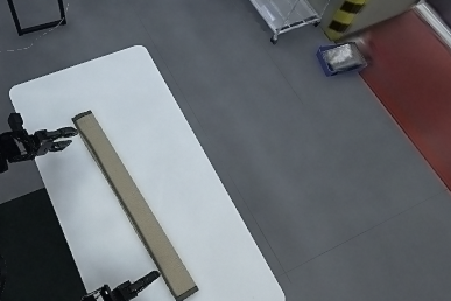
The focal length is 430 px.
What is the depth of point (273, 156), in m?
2.603
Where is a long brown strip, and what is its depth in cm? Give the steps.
Pixel: (170, 273)
Endpoints: (79, 114), (188, 297)
Span in pixels = √((188 - 79)² + (297 - 114)²) = 213 px
Actual span ≈ 78.9 cm
Depth = focal length · actual span / span in pixels = 430 · 78.9 / 213 = 159.3 cm
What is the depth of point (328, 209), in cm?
248.9
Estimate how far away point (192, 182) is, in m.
1.623
